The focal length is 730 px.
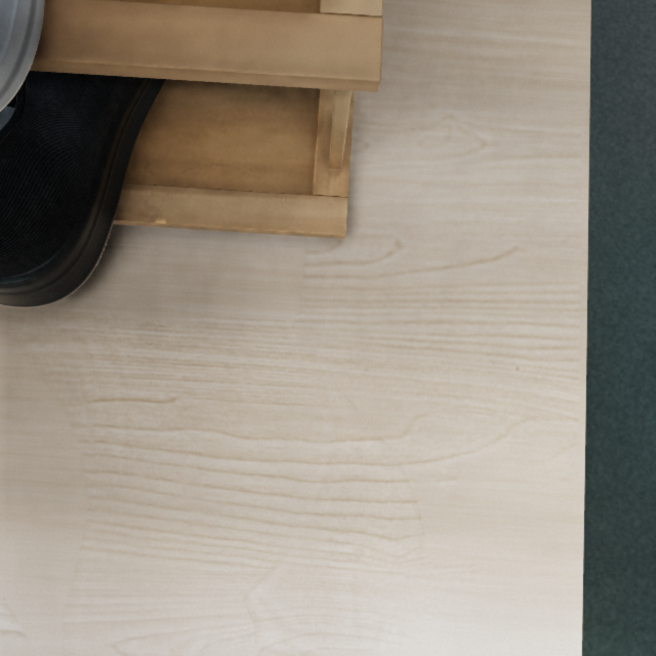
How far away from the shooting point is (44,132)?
33.2 centimetres

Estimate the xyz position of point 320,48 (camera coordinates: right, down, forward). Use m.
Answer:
(-0.002, -0.088, 0.230)

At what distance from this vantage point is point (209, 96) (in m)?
0.419

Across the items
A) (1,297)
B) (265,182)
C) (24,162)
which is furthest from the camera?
(265,182)

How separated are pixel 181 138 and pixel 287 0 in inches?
7.61

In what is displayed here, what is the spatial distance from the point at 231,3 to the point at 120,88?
0.163m

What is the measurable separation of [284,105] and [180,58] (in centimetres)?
19.7

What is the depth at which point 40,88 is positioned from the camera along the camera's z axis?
12.87 inches

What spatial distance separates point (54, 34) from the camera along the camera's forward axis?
9.00 inches

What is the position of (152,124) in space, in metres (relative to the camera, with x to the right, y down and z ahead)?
(-0.100, -0.116, 0.416)

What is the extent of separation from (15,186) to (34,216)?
18 millimetres

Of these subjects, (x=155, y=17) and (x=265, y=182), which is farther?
(x=265, y=182)

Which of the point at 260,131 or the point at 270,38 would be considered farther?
the point at 260,131

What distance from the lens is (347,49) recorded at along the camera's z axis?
23.0cm

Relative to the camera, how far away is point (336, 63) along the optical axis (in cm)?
22.9

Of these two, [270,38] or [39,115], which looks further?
[39,115]

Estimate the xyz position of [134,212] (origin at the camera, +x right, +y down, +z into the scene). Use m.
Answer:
(-0.108, -0.064, 0.406)

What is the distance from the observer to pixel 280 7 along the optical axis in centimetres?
23.4

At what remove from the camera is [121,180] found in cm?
40.0

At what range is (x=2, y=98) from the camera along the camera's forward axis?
216 millimetres

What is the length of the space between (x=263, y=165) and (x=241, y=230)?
3.9 centimetres

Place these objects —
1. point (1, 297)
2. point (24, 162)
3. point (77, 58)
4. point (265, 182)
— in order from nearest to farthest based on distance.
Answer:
point (77, 58)
point (24, 162)
point (1, 297)
point (265, 182)

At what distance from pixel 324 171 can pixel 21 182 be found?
162 mm
